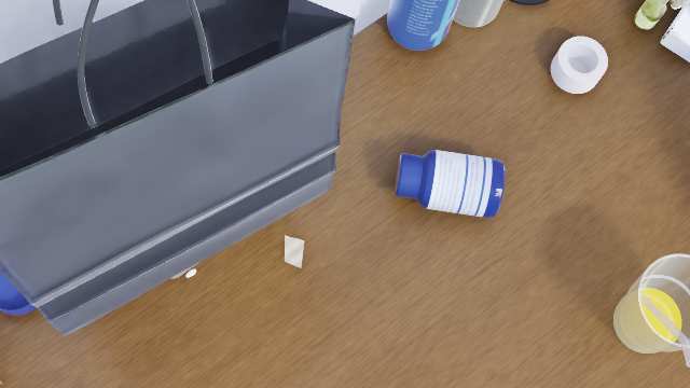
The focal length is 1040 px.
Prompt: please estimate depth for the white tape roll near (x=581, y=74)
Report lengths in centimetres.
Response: 106.2

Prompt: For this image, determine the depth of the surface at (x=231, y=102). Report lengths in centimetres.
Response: 61.3

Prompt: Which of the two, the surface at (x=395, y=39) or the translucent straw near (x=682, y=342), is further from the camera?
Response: surface at (x=395, y=39)

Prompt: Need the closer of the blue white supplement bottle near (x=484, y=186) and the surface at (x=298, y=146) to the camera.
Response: surface at (x=298, y=146)

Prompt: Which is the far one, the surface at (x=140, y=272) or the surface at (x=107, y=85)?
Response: surface at (x=140, y=272)

